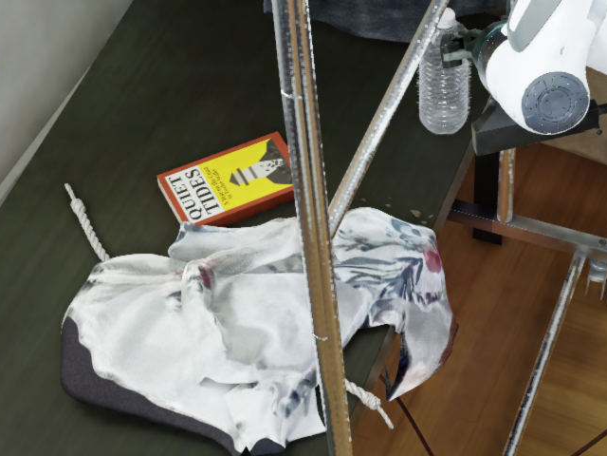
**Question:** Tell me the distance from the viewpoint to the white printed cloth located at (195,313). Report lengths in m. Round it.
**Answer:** 2.0 meters

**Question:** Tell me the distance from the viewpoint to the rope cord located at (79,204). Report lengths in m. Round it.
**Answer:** 2.2 meters

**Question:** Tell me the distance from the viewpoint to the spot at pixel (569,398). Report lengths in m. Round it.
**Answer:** 2.5 meters

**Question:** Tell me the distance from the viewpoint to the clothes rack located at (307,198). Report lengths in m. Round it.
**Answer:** 1.5 meters

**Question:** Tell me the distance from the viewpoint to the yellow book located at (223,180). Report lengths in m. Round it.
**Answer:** 2.2 meters

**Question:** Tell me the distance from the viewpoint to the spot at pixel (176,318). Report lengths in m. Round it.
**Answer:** 2.0 meters

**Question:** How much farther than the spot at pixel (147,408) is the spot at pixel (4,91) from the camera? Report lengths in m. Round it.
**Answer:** 0.6 meters

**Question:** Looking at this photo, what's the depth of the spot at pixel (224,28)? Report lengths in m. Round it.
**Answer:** 2.4 meters

